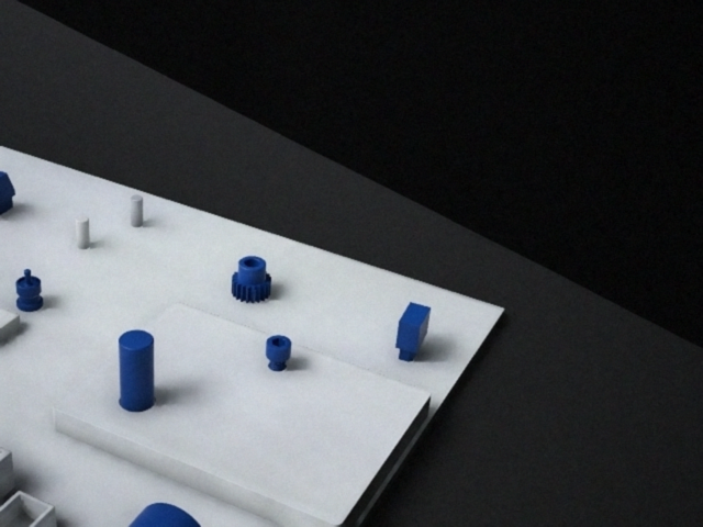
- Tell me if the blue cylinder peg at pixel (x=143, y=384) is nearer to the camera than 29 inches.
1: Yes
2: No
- 1
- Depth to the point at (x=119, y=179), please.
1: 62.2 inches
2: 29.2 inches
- 2
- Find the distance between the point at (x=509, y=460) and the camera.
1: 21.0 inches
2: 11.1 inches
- 1
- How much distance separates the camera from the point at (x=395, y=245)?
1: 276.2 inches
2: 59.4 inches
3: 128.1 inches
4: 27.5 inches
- 4
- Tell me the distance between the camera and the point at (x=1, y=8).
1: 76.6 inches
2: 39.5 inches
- 2
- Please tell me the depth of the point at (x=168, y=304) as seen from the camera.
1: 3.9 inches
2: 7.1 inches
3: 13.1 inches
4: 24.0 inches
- 4
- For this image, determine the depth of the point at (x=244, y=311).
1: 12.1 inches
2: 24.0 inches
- 2
